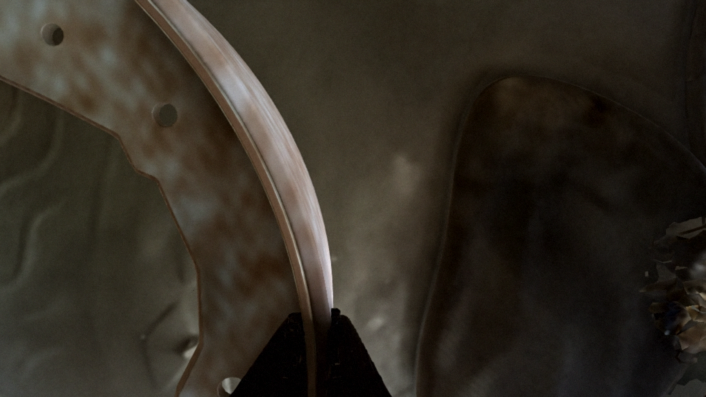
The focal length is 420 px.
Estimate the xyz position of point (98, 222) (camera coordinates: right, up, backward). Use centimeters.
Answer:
(-10.0, -1.0, -16.3)

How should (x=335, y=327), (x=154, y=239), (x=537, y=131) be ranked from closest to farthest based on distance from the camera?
(x=335, y=327), (x=537, y=131), (x=154, y=239)

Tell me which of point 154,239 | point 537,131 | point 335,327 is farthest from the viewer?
point 154,239

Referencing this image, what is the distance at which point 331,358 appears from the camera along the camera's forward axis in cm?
7.5

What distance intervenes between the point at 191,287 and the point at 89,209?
50mm

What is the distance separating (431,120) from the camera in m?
0.158

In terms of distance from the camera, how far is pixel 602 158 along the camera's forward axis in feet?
0.466

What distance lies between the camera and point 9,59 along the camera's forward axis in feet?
0.292

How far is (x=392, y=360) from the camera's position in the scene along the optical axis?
0.166 meters

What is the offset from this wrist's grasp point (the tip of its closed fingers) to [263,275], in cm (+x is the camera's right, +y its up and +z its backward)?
(-1.3, 1.3, -0.3)

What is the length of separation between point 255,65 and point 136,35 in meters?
0.070

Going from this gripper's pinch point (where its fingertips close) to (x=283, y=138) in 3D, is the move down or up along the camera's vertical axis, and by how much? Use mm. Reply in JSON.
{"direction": "up", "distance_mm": 45}

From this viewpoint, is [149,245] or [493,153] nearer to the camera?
[493,153]

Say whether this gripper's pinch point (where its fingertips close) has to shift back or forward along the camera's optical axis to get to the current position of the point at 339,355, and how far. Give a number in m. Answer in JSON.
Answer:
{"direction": "back", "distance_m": 0.024}

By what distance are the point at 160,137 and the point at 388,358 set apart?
120 mm

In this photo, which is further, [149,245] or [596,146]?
[149,245]

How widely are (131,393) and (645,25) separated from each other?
24.5 centimetres

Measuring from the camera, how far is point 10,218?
0.537 feet

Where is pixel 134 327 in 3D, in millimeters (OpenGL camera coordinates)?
(-87, -52, -166)

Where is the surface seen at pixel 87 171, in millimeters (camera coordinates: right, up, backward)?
(-103, 11, -162)

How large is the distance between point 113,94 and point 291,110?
7.4 centimetres

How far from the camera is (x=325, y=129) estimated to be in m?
0.159

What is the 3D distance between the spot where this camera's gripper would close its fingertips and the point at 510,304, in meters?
0.081

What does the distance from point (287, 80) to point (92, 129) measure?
0.078m

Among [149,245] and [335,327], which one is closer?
[335,327]

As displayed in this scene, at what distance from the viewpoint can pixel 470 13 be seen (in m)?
0.155

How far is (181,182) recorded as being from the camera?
95 mm
